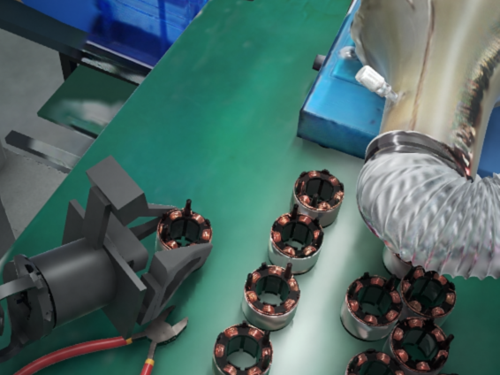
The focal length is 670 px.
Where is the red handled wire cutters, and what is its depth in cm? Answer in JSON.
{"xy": [161, 331], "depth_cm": 58.0}
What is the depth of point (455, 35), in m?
0.546
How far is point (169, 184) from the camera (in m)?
0.686
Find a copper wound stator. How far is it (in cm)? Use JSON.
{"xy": [177, 219], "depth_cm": 60.0}
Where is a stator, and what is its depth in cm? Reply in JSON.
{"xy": [366, 362], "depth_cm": 54.4}
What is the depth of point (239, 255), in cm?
64.0
